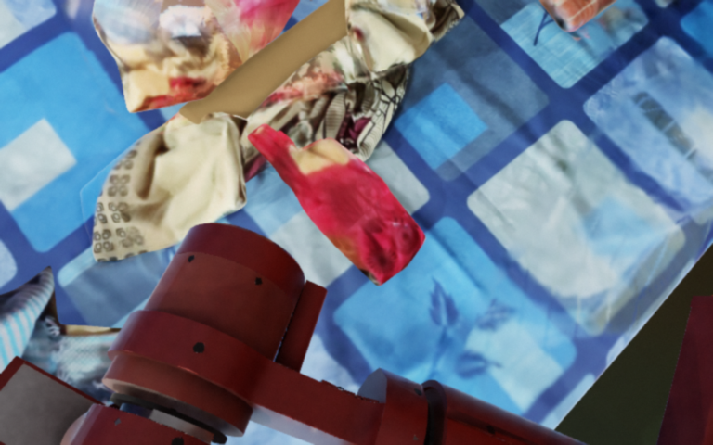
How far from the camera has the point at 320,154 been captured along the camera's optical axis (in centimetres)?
52.4

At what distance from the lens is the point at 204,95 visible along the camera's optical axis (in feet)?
1.87

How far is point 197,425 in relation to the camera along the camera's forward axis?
184 mm

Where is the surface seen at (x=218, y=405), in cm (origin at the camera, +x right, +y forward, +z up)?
(-5.0, 18.6, -6.7)

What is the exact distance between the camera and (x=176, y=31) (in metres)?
0.53

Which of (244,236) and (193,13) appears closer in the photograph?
(244,236)

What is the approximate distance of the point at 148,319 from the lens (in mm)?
192

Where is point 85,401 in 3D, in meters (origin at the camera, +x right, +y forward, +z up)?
(-0.164, 0.307, -0.109)

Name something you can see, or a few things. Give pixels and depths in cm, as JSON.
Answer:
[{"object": "red cloth", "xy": [391, 245], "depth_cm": 53.0}, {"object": "cream cloth", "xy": [121, 222], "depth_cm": 55.9}]

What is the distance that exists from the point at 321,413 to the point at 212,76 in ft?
1.46

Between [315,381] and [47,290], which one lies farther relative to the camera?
[47,290]

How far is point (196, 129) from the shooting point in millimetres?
584

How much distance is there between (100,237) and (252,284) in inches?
16.98

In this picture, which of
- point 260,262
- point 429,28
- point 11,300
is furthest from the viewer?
point 429,28

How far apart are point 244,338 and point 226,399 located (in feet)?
0.07

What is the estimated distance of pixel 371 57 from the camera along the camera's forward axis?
59.1 cm

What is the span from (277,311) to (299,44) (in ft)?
1.58

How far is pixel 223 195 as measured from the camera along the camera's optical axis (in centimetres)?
56.4
